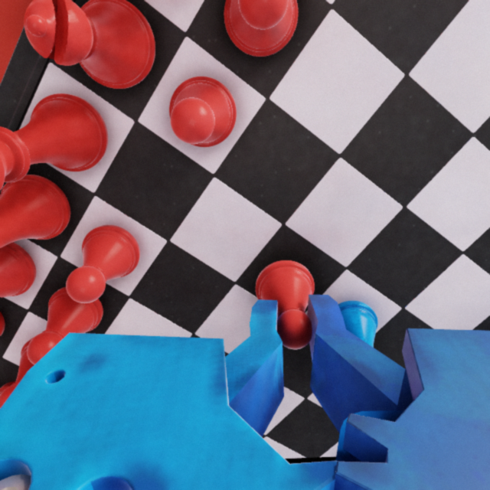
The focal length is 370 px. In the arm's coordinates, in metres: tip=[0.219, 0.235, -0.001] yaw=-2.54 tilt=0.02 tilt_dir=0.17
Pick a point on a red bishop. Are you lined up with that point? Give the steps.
Red bishop: at (121, 41)
Where the gripper would land: (240, 271)
Gap right in the picture ≈ -0.022 m
Gap up in the picture ≈ 0.055 m
Picture right, in the arm's axes = (cos(yaw), sin(yaw)) = (cos(-2.54), sin(-2.54)) = (-0.824, -0.566)
Picture up, in the arm's axes = (-sin(yaw), cos(yaw)) = (0.566, -0.824)
Move = gap right × picture right + gap up × picture up = -0.022 × (-0.824, -0.566) + 0.055 × (0.566, -0.824) = (0.049, -0.033) m
New position = tip + move = (0.219, 0.235) + (0.049, -0.033) = (0.268, 0.202) m
Distance to move = √(0.049² + (-0.033)²) = 0.059 m
Lined up (within 0.02 m)? 0.059 ≥ 0.02, so no
